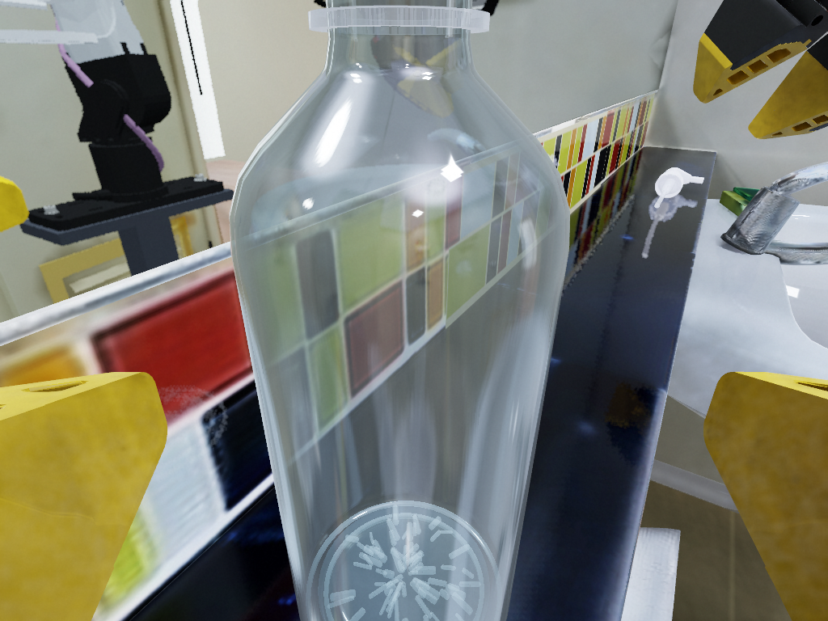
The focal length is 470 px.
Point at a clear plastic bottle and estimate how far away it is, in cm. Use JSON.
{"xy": [351, 283], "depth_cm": 6.7}
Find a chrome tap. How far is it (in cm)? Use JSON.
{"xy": [792, 185], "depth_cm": 54.9}
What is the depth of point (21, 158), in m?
0.090
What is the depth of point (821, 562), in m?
0.060
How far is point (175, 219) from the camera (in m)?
0.120
